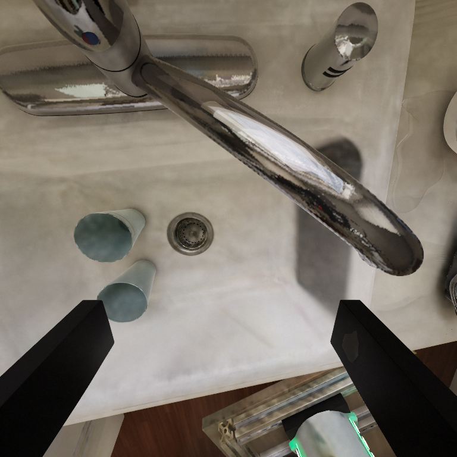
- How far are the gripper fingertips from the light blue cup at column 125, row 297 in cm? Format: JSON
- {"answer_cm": 39.9}
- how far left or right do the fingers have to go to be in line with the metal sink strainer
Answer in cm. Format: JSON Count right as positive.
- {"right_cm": -8.6}
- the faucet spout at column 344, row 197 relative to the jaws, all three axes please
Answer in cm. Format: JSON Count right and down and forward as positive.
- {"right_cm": 6.1, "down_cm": -4.1, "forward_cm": 2.5}
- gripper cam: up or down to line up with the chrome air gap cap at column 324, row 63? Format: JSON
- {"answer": "up"}
